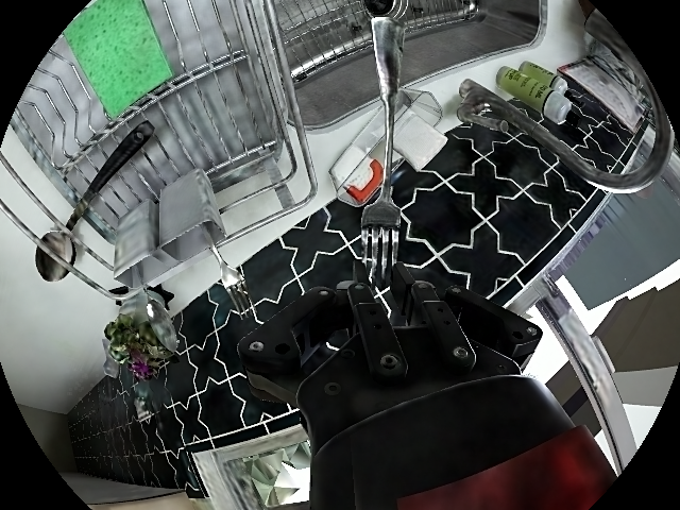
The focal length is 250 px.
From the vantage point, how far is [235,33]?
0.592 ft

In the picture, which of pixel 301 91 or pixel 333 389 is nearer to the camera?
pixel 333 389

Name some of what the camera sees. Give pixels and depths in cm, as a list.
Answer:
- curved spout (555,147): 25.9 cm
- clear sponge holder (368,145): 34.5 cm
- metal dish rack (270,167): 30.4 cm
- green sponge (142,58): 11.2 cm
- fork (383,215): 15.8 cm
- grey utensil holder (154,244): 22.7 cm

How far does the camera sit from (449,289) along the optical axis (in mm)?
123

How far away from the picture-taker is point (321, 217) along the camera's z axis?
466mm

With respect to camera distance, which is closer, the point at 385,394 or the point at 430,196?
the point at 385,394

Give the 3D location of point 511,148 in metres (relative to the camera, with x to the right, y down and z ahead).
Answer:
(0.351, -0.218, 0.383)

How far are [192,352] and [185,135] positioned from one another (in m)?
0.434

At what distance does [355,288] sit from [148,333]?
13.12 inches

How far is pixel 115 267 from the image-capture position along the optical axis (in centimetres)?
20.8

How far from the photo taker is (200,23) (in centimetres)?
15.1

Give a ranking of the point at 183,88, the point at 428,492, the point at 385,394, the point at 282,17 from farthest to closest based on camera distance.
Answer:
1. the point at 282,17
2. the point at 183,88
3. the point at 385,394
4. the point at 428,492

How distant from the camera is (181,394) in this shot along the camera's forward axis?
1.338 feet

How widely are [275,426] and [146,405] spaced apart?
1.452 ft

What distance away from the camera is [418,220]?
0.393 meters

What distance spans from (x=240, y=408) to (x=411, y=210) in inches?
18.31

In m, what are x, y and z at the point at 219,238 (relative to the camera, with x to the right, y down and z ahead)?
(-0.139, -0.019, 0.259)

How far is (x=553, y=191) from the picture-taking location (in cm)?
31.9
